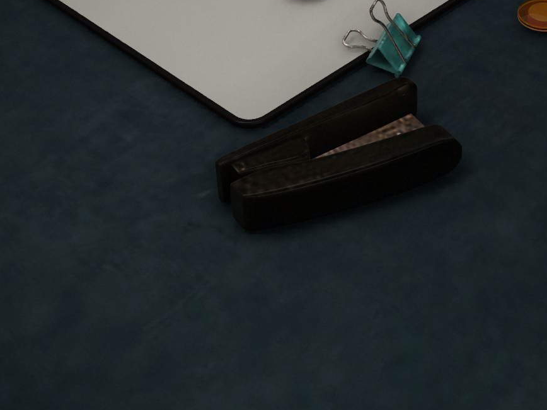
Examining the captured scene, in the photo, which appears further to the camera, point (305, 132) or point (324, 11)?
point (324, 11)

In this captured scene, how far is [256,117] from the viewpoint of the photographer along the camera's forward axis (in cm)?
83.2

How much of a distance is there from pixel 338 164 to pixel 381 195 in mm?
29

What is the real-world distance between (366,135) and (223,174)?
0.077m

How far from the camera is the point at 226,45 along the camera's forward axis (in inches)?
34.66

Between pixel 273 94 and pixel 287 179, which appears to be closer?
pixel 287 179

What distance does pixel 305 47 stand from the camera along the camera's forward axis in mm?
875

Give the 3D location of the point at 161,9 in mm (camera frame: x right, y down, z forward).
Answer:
(-65, -113, 909)

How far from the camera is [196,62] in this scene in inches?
34.26

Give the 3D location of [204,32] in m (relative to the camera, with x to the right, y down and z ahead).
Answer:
(-0.039, -0.098, 0.890)

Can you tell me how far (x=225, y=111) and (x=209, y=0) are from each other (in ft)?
0.340

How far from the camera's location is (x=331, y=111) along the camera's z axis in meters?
0.794

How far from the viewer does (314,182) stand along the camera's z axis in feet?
2.491

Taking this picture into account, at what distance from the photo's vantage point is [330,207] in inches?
30.38

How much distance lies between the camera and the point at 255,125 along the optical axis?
0.829 metres

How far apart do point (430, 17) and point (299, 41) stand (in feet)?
0.253
